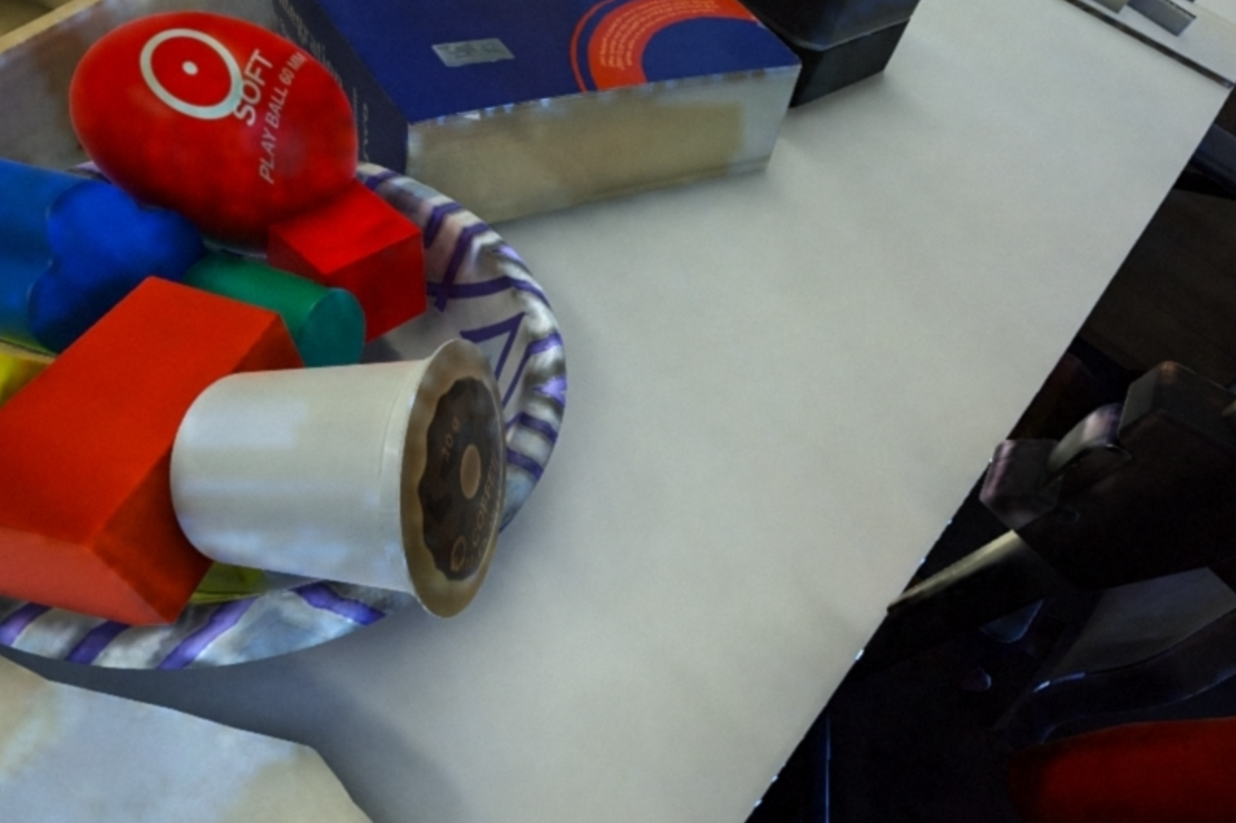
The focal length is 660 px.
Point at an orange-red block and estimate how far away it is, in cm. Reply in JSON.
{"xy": [59, 497], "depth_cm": 10.0}
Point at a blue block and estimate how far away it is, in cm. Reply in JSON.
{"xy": [0, 229], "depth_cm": 12.9}
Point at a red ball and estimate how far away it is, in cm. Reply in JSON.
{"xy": [164, 91], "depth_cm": 13.7}
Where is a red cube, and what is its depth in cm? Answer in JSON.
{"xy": [342, 250], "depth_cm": 16.3}
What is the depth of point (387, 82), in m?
0.211
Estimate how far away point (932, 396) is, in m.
0.261
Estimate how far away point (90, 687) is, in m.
0.143
